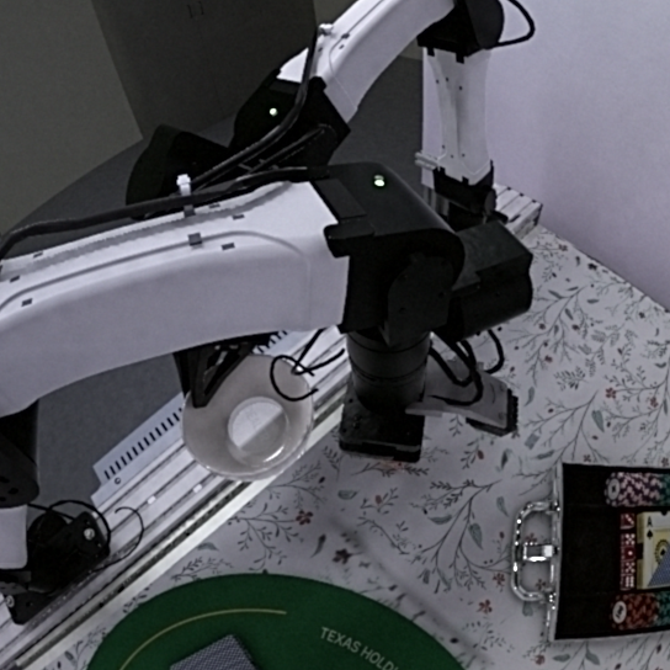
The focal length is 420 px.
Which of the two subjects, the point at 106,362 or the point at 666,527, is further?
the point at 666,527

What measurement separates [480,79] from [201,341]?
44.1 centimetres

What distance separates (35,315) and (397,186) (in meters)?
0.17

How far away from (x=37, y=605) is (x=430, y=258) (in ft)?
1.93

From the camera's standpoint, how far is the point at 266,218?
0.555 ft

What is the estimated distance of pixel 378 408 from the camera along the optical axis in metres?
0.31

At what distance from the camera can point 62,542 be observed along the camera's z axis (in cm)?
40.8

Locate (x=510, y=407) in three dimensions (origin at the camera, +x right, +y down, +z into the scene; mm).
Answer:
(150, 60, 331)

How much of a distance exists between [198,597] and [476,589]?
0.30m

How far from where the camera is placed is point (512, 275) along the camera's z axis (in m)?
0.25

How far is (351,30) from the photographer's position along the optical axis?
0.28m

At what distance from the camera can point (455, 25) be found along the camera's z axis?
1.095 feet

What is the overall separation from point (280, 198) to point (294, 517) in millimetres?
371

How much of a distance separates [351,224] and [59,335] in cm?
12.8

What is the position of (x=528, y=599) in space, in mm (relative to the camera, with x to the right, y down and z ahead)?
(202, 270, 338)

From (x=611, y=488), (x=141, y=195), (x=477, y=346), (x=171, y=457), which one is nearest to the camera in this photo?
(x=141, y=195)

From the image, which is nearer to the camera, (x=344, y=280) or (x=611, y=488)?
(x=344, y=280)

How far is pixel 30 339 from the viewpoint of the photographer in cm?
13.7

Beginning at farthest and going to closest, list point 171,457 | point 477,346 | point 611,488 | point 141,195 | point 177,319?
point 477,346 > point 171,457 > point 611,488 > point 141,195 > point 177,319

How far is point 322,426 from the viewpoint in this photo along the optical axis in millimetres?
525

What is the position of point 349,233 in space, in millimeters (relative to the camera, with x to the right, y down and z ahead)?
(6, -40, 162)

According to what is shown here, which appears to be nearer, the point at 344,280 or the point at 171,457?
the point at 344,280

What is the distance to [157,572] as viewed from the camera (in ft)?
1.39
